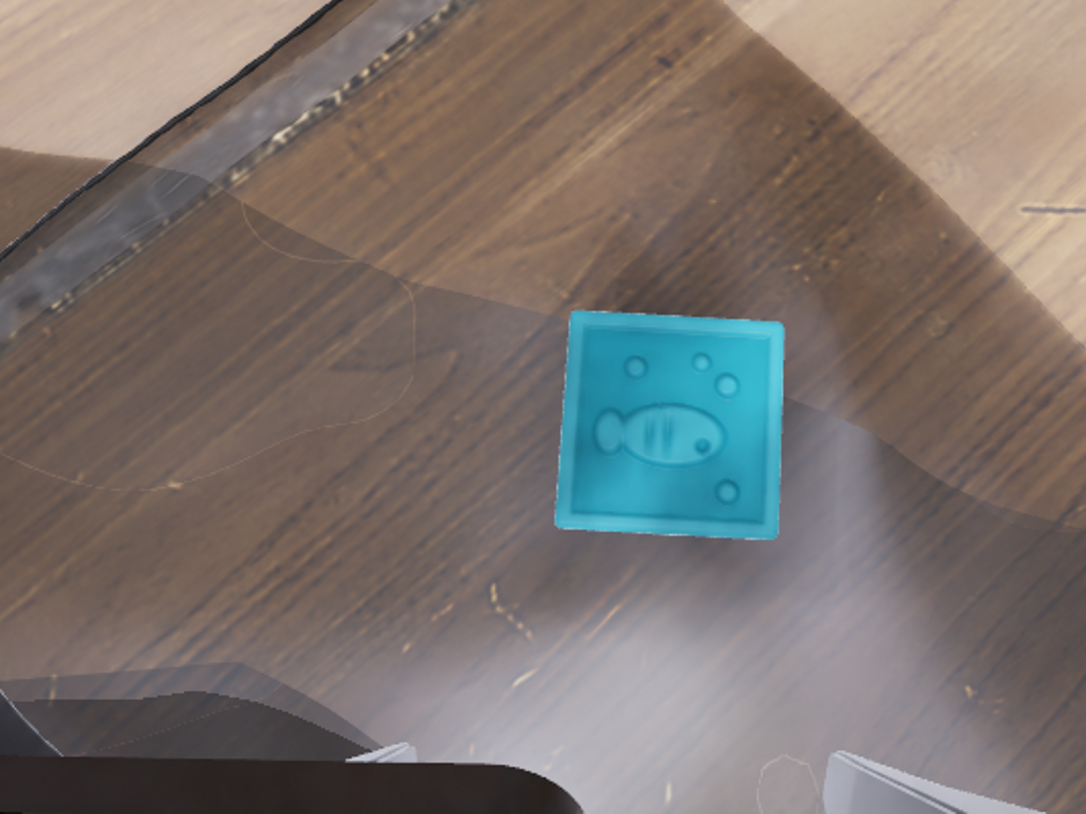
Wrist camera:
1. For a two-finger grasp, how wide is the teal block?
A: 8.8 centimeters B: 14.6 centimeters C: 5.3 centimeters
C
